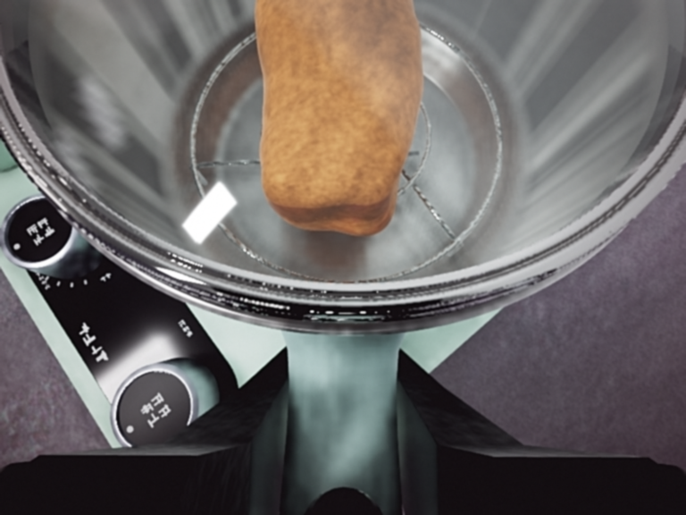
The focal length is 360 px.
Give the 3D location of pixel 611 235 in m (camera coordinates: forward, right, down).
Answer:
(0.062, 0.046, -0.004)

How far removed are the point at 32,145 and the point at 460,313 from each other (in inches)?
3.30

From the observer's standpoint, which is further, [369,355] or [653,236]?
[653,236]

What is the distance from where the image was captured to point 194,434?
2.81 inches

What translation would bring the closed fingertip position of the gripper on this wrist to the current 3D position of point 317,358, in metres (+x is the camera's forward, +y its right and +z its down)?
(-0.045, -0.005, -0.008)

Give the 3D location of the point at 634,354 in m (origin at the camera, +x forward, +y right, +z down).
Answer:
(0.206, 0.167, 0.055)

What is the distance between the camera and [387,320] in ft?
0.203

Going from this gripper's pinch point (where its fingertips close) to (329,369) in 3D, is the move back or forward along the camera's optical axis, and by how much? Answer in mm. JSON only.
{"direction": "back", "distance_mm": 46}

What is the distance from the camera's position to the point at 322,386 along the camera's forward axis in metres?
0.080

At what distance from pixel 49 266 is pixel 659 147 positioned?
188mm

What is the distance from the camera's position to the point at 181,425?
12.8 centimetres

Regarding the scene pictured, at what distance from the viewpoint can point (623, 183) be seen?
0.065 metres

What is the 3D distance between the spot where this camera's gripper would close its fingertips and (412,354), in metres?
0.040

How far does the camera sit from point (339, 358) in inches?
3.17

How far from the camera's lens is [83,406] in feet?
0.661

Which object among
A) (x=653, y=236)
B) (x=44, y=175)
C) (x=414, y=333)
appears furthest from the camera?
(x=653, y=236)

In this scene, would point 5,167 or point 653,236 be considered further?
point 653,236

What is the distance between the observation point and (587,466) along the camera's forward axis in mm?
48

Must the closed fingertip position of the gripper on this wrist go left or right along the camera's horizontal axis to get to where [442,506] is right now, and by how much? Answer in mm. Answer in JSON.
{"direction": "right", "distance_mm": 19}

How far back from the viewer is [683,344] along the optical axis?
0.207m

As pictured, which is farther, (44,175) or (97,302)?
(97,302)

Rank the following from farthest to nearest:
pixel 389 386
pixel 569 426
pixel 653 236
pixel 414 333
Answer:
pixel 653 236
pixel 569 426
pixel 414 333
pixel 389 386

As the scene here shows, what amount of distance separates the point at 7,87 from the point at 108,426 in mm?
131

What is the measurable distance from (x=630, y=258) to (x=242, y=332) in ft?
0.747

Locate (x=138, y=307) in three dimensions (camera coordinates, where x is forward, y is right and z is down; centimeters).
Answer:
(15.6, -8.8, 2.1)

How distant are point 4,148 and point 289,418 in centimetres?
17.8

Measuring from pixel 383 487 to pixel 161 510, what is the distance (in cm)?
5.0
